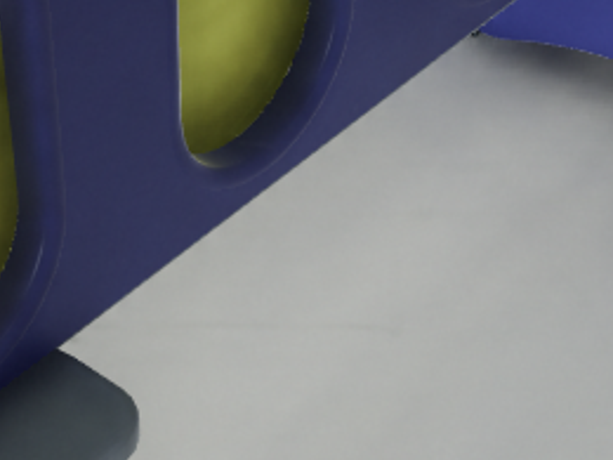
Looking through the camera, point (15, 15) is about 12 centimetres away.
Looking through the camera, point (515, 380) is about 21 centimetres away.
Looking through the camera, point (83, 46) is about 13 centimetres away.
Looking through the camera, point (201, 406) is about 20 centimetres away.
Looking through the camera, point (260, 121) is about 16 centimetres away.
Looking through the camera, point (446, 347) is about 21 centimetres away.
From the look of it, point (328, 187) is 23 centimetres from the camera.
Measured in 3D, the distance from point (328, 187) to point (260, 121) is 8 centimetres.
